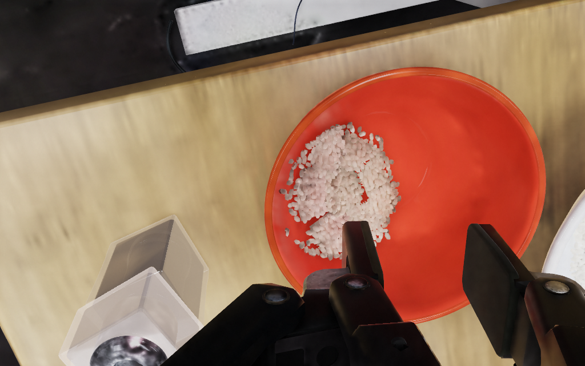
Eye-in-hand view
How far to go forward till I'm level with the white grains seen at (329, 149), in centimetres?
About 8.0 centimetres.
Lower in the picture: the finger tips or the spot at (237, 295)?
The spot at (237, 295).
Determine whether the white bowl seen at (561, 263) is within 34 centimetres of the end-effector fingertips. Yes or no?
Yes.
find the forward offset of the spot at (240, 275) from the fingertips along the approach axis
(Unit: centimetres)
About 9.7 centimetres.
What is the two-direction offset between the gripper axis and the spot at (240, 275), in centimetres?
6.7 centimetres left / 6.1 centimetres down.
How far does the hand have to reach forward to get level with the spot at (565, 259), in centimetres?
About 10.5 centimetres.
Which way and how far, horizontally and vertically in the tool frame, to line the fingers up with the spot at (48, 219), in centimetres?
15.4 centimetres left / 2.7 centimetres down.
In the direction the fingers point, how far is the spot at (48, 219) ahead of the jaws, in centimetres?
About 8.4 centimetres.
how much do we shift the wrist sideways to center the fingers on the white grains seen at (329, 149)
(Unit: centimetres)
2.4 centimetres left.
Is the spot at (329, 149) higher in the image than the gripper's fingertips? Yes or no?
Yes.
